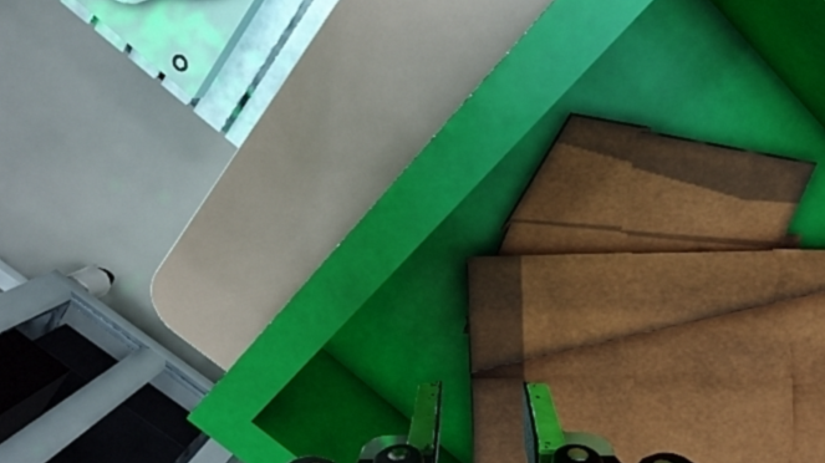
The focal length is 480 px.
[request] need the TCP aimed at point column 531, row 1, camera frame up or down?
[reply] up
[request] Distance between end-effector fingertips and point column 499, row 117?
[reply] 9.8cm
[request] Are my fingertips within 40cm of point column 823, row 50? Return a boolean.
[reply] true
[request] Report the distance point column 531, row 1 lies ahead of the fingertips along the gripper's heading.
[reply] 8.0cm
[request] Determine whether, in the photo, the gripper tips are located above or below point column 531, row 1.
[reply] below
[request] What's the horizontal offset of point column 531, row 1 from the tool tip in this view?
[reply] right by 2.3cm
